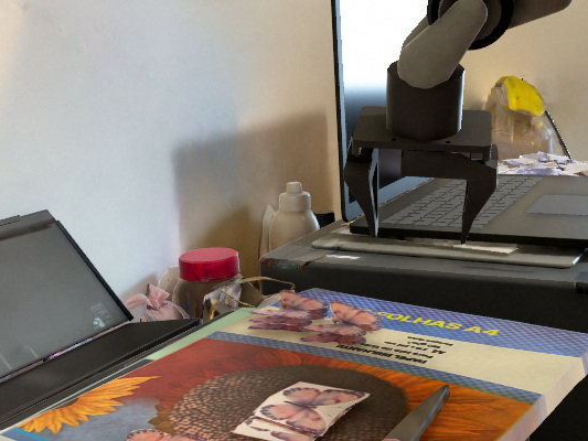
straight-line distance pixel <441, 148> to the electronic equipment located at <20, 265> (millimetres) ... 327
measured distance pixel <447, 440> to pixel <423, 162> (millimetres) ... 269
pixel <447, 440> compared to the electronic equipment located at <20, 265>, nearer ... pixel <447, 440>
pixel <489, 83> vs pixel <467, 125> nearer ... pixel <467, 125>
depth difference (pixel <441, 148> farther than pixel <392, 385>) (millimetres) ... 143
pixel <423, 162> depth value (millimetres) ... 653
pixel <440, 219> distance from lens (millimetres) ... 926
